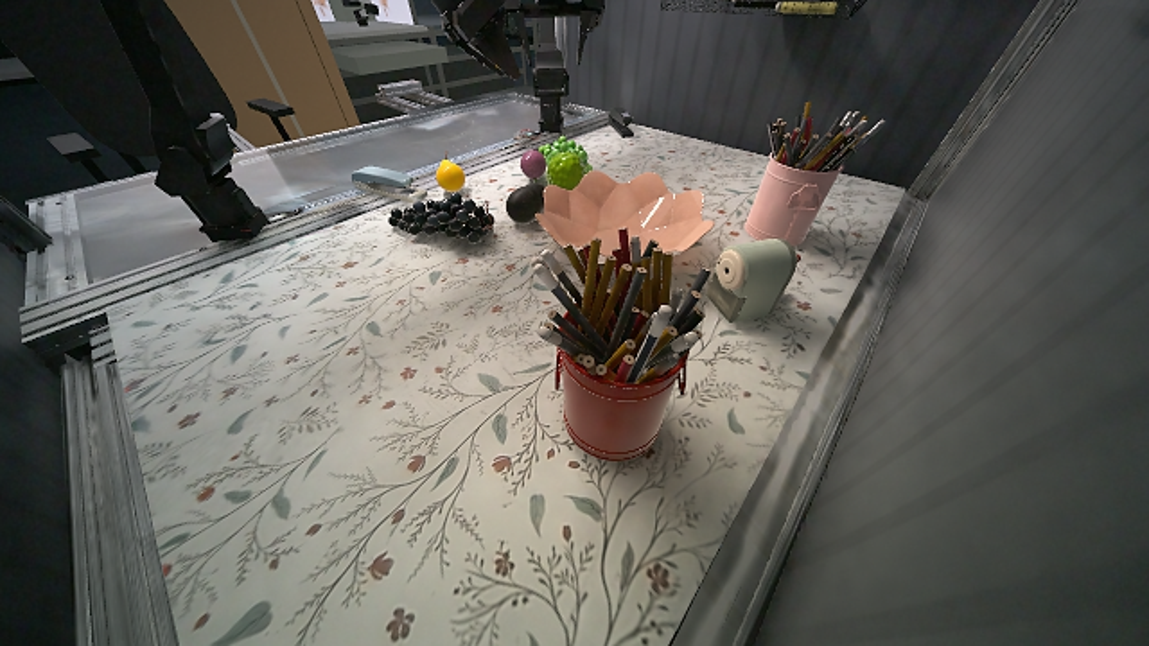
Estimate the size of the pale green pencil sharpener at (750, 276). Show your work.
Physical size ≈ 10.3 cm
Endpoints: (728, 321), (770, 238)
Size in the image = √((770 − 728)² + (321 − 238)²) = 93 px
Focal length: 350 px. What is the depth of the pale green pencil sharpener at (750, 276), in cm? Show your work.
Distance from the camera = focal length × physical size ÷ size in the image = 350 × 10.3 ÷ 93 = 38.8 cm
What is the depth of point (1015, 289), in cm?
20.0
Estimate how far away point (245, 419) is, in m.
0.333
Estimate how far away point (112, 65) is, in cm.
124.1
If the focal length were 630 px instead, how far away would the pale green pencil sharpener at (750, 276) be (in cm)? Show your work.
Distance from the camera = focal length × physical size ÷ size in the image = 630 × 10.3 ÷ 93 = 69.8 cm
